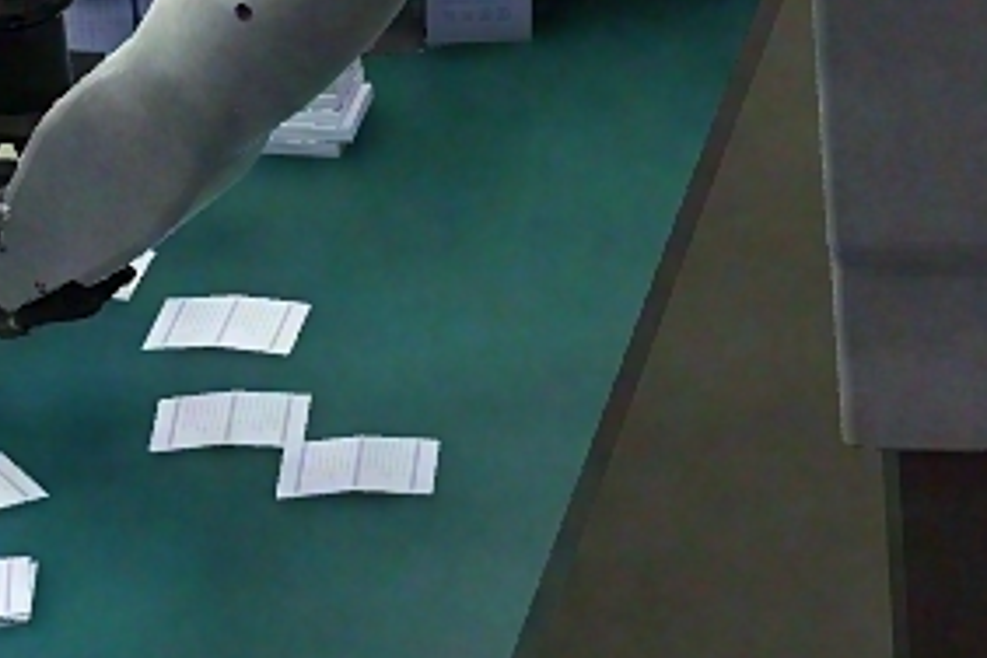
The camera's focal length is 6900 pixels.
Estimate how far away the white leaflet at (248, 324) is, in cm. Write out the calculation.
True size ≈ 8.4 cm
Opposite edges: (154, 322), (300, 326)
Size in the image = √((300 − 154)² + (326 − 322)²) = 146 px
Depth = focal length × true size / size in the image = 6900 × 8.4 / 146 = 397.0 cm
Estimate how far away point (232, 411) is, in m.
3.814
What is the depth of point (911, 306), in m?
3.592
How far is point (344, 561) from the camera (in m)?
3.668
